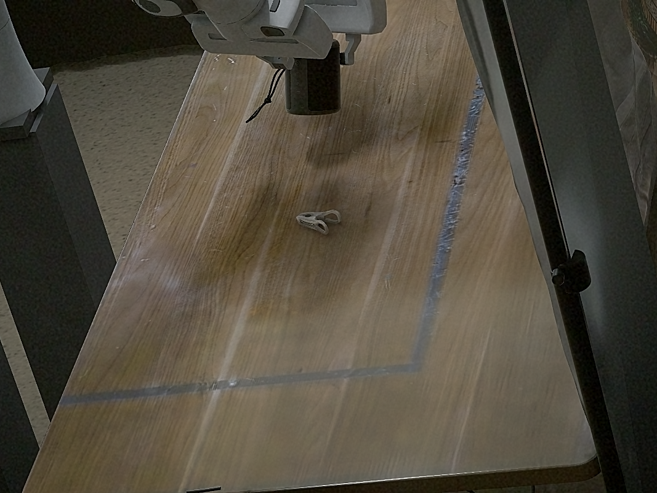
Q1. how far between the gray clothespin at pixel x=316, y=219 and the surface at x=214, y=19
[feet] Use a full sentence.
A1. The vector from the gray clothespin at pixel x=316, y=219 to the surface at x=214, y=19 has a length of 1.0 ft.

Q2. how far between the surface at x=484, y=176 and the surface at x=422, y=259
[feet] Use a full sentence.
A2. The vector from the surface at x=484, y=176 to the surface at x=422, y=259 has a length of 0.7 ft.

Q3. how far between the surface at x=61, y=447 and the surface at x=297, y=144
[feet] Use a full sentence.
A3. The vector from the surface at x=61, y=447 to the surface at x=297, y=144 has a length of 2.3 ft.

Q4. how far between the surface at x=435, y=142 and the surface at x=114, y=274
[feet] Use a full sentence.
A4. The vector from the surface at x=435, y=142 to the surface at x=114, y=274 has a length of 1.6 ft.

